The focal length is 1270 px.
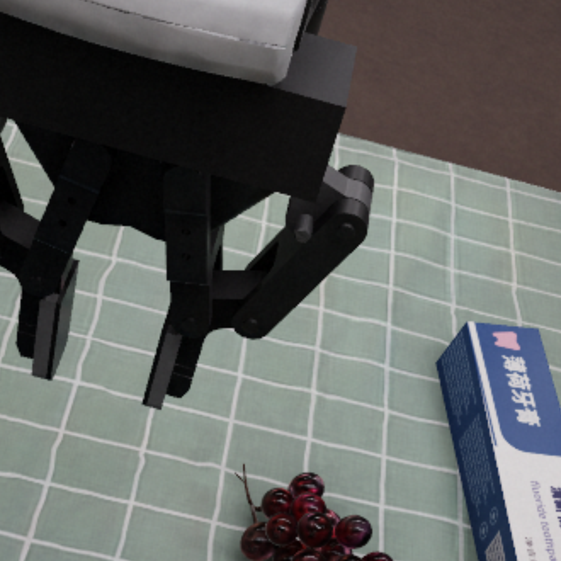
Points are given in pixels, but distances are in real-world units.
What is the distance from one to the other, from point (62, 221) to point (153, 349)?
0.43 metres

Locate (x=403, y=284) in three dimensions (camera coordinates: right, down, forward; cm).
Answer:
(8.6, 0.3, 89.4)

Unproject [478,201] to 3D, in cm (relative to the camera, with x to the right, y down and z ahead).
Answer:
(15.4, -6.2, 99.4)

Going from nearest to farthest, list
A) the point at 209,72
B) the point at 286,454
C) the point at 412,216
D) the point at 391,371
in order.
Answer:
1. the point at 209,72
2. the point at 286,454
3. the point at 391,371
4. the point at 412,216

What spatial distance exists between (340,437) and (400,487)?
47mm

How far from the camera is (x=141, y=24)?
9.38 inches

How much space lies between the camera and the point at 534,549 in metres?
0.69

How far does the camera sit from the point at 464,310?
35.06 inches

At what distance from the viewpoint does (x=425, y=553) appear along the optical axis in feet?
2.36

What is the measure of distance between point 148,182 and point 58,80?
0.322 ft

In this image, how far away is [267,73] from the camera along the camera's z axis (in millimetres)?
245

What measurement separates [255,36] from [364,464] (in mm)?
547

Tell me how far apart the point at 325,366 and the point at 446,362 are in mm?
80

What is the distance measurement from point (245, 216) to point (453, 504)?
268 millimetres

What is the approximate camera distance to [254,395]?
781 millimetres

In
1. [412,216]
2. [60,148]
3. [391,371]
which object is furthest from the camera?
[412,216]

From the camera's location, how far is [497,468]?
72.6cm

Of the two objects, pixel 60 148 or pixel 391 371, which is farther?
pixel 391 371

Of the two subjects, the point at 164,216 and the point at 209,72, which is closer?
the point at 209,72

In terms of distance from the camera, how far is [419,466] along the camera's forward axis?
2.525ft

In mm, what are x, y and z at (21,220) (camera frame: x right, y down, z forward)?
(-80, -19, 391)

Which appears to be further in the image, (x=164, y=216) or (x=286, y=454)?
(x=286, y=454)

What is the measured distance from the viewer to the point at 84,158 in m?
0.34
